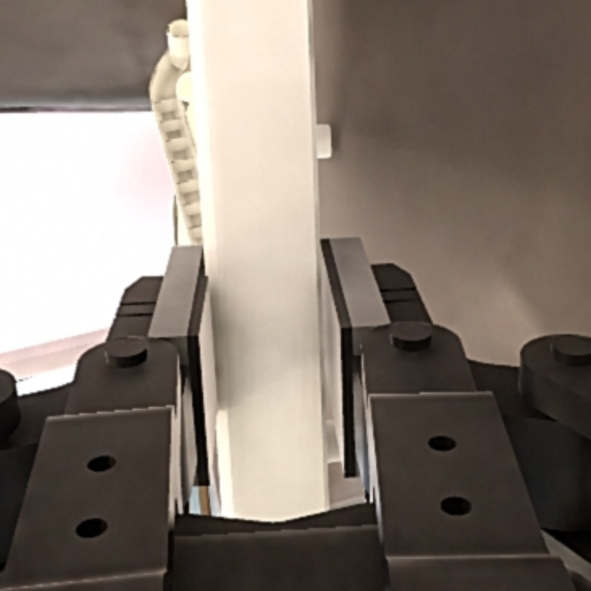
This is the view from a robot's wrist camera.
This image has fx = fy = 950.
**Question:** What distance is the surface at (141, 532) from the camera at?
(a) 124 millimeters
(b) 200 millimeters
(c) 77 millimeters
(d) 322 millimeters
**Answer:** c

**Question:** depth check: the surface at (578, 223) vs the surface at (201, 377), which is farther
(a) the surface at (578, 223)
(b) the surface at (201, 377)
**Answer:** a

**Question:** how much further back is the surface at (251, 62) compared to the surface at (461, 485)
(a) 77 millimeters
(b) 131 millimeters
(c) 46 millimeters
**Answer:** c

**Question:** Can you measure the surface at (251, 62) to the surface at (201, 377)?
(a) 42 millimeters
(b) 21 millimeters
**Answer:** a

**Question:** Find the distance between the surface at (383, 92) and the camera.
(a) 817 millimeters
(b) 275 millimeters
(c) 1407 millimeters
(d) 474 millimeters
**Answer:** d

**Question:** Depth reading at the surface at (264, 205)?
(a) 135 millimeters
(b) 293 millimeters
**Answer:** a

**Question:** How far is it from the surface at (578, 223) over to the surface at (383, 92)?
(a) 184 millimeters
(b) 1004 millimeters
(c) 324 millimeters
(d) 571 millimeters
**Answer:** a

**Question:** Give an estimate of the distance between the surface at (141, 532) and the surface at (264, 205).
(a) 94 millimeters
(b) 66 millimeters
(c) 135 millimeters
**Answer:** b

